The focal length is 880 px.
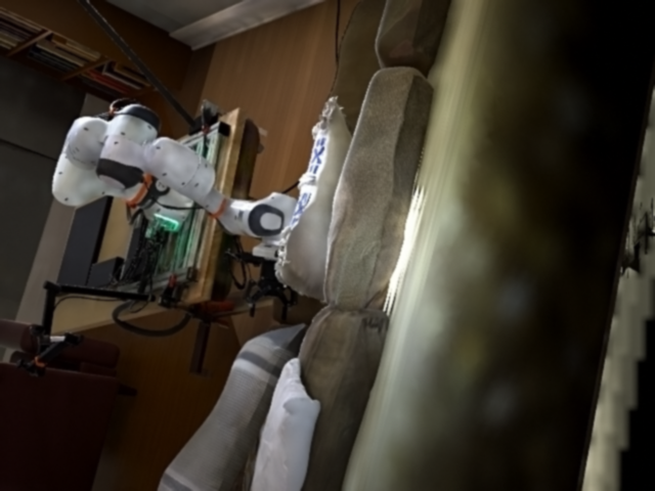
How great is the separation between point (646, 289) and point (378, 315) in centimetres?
77.5

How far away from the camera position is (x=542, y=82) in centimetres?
199.0

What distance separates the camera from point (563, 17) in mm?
2025

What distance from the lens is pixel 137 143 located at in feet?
7.073

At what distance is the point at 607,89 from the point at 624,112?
0.083 meters

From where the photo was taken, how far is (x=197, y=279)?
2.532 meters

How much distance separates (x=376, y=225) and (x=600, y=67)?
74.9 cm

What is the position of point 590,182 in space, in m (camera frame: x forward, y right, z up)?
(2.090, 0.620, 0.149)

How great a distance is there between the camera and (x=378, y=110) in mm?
1848

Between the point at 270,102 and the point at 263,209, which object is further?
the point at 270,102

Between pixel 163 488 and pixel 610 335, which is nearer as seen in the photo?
pixel 610 335

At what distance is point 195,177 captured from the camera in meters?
2.178

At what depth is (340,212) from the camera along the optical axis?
1887 mm

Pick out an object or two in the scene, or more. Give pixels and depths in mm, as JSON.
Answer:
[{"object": "white cloth", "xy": [294, 440], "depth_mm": 1666}, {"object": "cushion", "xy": [338, 353], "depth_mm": 1710}]

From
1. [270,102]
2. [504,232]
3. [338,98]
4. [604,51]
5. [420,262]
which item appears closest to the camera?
[420,262]

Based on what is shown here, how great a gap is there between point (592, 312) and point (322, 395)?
766mm

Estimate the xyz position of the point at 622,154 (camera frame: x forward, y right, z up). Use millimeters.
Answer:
(2159, 721, 221)

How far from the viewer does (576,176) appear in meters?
2.062
